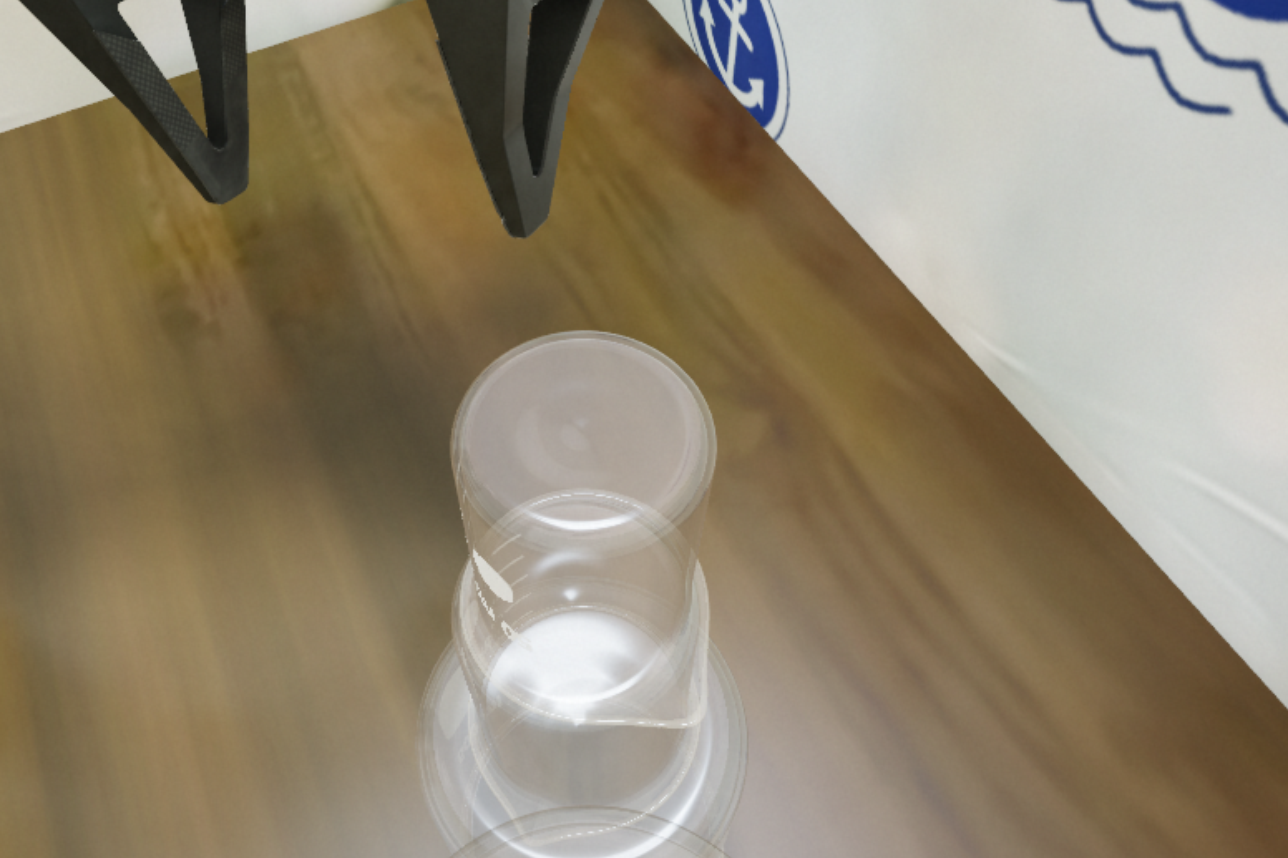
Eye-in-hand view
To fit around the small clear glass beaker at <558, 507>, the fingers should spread 0.04 m.
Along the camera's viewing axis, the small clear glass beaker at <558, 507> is 0.15 m out.
